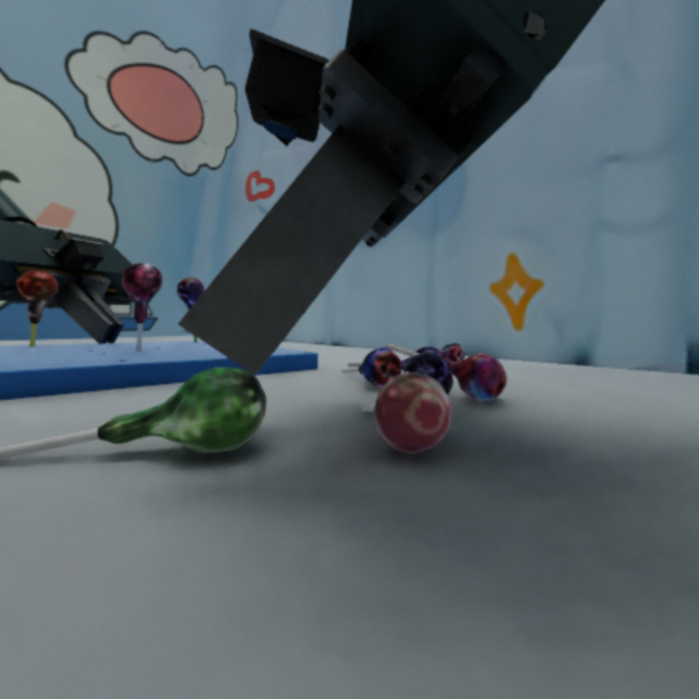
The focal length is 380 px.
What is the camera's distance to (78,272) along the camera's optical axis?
433mm

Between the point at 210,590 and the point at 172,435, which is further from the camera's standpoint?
the point at 172,435

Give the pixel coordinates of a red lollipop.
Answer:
[41, 288]

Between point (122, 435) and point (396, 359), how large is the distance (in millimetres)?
153

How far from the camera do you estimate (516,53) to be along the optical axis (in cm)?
6.5

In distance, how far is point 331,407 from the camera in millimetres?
200

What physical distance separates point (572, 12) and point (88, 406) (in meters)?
0.240

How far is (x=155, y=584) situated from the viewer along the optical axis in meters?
0.074

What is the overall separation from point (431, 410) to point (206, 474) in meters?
0.069

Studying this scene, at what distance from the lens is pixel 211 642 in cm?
6.1

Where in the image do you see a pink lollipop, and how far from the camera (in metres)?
[139,291], 0.320 metres

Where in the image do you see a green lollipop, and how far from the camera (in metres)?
(226,394), 0.128 metres

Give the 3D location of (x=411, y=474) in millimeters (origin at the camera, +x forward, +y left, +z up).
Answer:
(115, -21, -36)

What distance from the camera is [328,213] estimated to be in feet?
0.345

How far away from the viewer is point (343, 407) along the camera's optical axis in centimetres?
19.9

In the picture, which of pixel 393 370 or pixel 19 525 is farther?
pixel 393 370

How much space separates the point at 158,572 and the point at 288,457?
2.23 inches

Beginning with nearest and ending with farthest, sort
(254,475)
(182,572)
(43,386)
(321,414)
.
(182,572) < (254,475) < (321,414) < (43,386)

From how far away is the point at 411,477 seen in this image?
0.369ft

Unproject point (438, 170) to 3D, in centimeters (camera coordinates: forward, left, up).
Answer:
(8.8, -2.4, 4.5)
